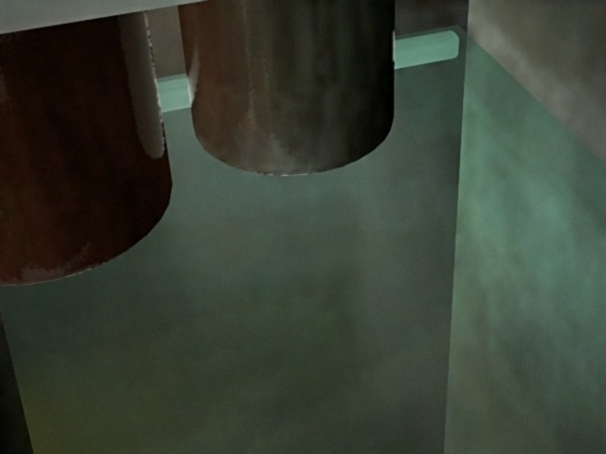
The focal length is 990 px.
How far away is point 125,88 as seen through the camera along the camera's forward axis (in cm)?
32.0

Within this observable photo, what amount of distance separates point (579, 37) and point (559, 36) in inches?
0.66

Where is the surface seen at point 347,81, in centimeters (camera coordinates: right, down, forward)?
(1.6, -5.4, 36.5)

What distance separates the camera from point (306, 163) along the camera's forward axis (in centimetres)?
37.9

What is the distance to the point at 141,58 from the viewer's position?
32.8 cm

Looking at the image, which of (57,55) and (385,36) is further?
(385,36)

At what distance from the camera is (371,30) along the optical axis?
36.1cm

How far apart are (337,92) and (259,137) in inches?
1.35

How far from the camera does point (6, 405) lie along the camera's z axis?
185 millimetres

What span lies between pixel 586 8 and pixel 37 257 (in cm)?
22.7

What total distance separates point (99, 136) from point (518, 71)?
0.710 ft

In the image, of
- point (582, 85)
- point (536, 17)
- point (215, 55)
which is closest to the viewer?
point (215, 55)

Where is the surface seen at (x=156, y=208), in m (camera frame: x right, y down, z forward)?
(-0.053, -0.007, 0.356)

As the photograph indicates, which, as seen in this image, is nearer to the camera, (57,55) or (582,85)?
(57,55)

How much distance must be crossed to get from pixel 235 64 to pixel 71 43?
77 millimetres

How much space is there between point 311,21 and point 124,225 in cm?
9.6

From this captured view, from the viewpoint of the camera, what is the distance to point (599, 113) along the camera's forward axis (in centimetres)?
39.1

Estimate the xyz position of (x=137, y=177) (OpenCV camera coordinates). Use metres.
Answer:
(-0.057, -0.017, 0.339)

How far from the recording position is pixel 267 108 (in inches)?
14.37

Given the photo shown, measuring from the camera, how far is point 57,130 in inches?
12.06

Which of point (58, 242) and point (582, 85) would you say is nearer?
point (58, 242)

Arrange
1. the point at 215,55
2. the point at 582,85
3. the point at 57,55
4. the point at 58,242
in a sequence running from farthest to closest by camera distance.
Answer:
the point at 582,85
the point at 215,55
the point at 58,242
the point at 57,55

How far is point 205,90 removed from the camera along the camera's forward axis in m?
0.376
